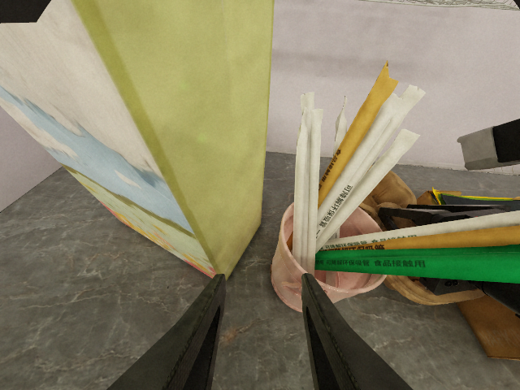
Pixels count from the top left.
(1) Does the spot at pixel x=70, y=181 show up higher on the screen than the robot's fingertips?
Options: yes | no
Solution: yes
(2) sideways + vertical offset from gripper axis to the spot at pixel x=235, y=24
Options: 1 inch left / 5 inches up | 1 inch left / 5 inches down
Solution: 1 inch left / 5 inches up
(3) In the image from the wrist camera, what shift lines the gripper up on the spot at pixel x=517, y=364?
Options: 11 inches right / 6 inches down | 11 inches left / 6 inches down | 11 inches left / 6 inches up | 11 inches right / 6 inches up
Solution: 11 inches right / 6 inches down
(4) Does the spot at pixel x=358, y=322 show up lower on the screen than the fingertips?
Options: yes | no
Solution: yes
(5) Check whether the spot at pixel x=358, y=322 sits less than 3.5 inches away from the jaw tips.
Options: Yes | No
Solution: No
